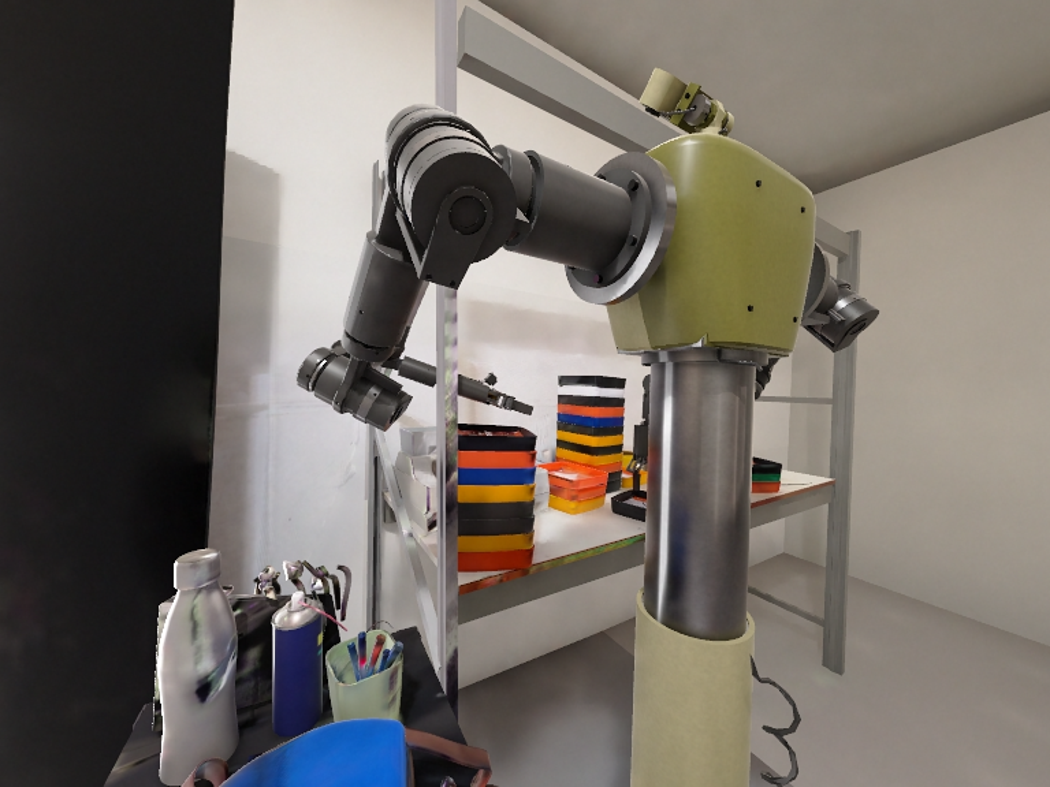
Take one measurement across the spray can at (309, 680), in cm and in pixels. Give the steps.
Real size ~ 15.7 cm
Opposite edges: (309, 598), (309, 728)
Size in the image = 728 - 598 = 130 px
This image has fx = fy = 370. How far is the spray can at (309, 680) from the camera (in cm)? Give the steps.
Depth = focal length * real size / size in the image = 370 * 15.7 / 130 = 44.7 cm
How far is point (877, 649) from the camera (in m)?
1.915
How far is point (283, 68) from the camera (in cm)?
117.9
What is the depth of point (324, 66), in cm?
123.8
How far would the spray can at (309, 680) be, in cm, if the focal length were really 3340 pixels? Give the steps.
Depth = focal length * real size / size in the image = 3340 * 15.7 / 130 = 403.4 cm
